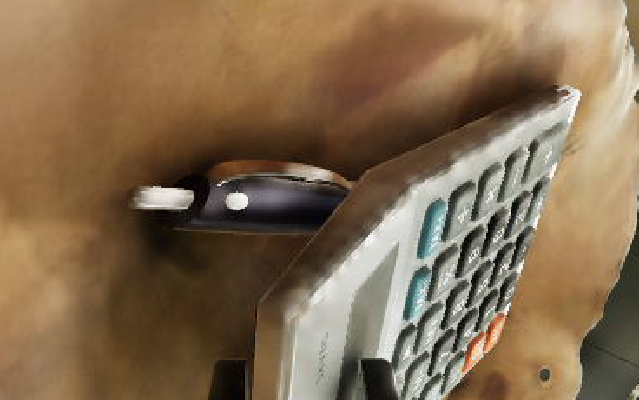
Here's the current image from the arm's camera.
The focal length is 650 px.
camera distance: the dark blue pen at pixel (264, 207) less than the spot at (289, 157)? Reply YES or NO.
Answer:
YES
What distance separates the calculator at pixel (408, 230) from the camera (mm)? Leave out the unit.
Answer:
137
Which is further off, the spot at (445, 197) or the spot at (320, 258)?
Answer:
spot at (445, 197)
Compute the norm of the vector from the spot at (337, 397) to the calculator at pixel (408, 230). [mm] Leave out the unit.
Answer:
37
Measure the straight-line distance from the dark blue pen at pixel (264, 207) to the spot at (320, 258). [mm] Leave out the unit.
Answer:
26
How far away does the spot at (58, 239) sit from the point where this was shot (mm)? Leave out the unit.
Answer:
103
